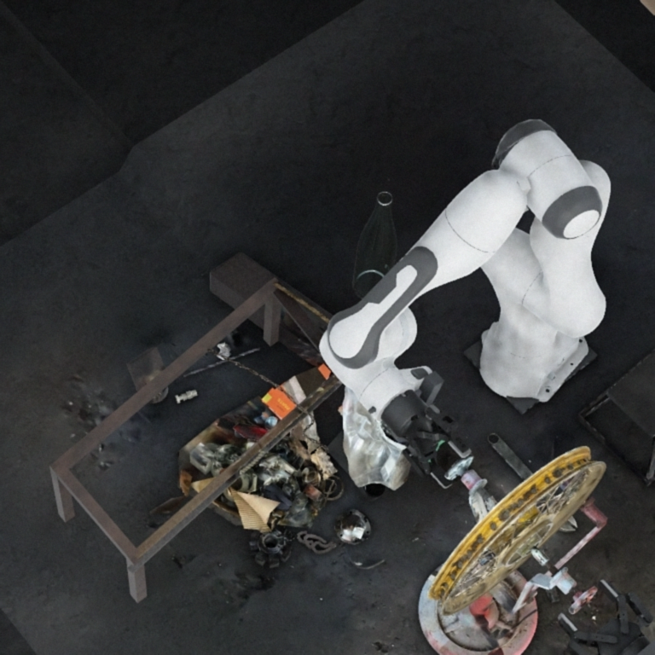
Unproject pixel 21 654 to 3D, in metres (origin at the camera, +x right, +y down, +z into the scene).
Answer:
(-0.555, 0.594, 3.315)

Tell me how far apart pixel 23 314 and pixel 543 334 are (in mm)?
1046

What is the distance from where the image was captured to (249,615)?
3.375 m

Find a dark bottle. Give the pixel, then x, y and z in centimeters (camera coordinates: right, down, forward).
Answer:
(378, 240), at (9.6, -16.5, 344.9)

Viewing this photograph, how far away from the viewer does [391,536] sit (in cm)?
346.6

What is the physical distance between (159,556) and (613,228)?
3.783ft

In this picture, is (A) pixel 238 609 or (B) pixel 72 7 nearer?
(A) pixel 238 609

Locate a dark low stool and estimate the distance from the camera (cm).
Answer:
(634,402), 340.9 cm

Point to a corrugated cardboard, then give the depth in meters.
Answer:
(252, 517), 3.352 meters

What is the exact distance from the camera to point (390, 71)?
12.859 ft

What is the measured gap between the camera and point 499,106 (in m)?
3.891

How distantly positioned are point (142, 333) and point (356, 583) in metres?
0.670

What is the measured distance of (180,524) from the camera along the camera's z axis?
325.4 cm

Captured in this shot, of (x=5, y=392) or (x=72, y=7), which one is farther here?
(x=72, y=7)

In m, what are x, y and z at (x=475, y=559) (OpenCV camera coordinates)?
(0.236, 0.369, 2.908)

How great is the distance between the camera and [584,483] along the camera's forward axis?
315.4cm

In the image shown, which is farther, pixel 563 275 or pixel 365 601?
pixel 365 601

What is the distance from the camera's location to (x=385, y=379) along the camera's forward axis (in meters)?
3.143

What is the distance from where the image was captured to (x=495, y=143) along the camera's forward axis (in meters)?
3.844

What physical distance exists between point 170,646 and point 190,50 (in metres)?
1.310
